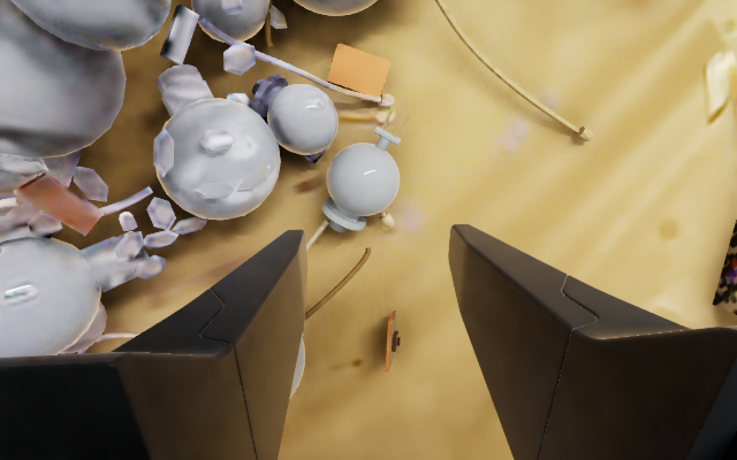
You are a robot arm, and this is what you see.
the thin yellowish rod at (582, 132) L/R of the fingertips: right
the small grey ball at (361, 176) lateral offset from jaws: left 0.1 inches
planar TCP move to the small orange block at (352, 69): left 0.2 inches, up 1.3 inches
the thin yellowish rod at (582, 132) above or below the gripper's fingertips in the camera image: above
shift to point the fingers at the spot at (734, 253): right 5.5 inches, down 1.3 inches
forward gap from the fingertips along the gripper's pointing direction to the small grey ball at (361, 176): 1.3 inches
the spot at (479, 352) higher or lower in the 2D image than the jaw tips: lower
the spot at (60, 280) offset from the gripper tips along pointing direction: 0.4 inches
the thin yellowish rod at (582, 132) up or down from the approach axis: up
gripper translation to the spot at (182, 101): left 2.2 inches, up 1.0 inches, forward 1.7 inches
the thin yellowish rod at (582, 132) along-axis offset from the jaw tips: 2.2 inches
